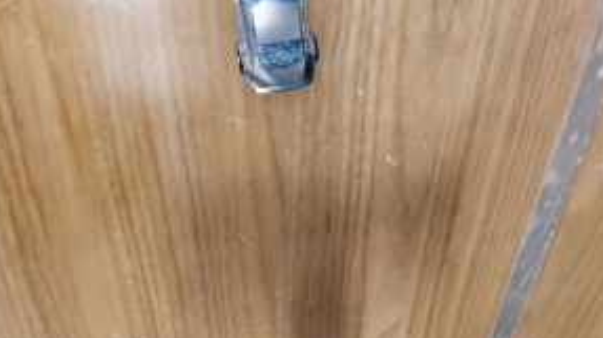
What's the camera's distance to point (225, 150)? 7.7 inches
Who is nearer to the camera, point (53, 108) or point (356, 106)? Point (53, 108)
Point (505, 276) vs point (593, 114), which is nearer the lens? Point (593, 114)
Give me the range from the camera to point (181, 171). 7.8 inches
What depth does the camera see point (333, 30) at? 7.0 inches
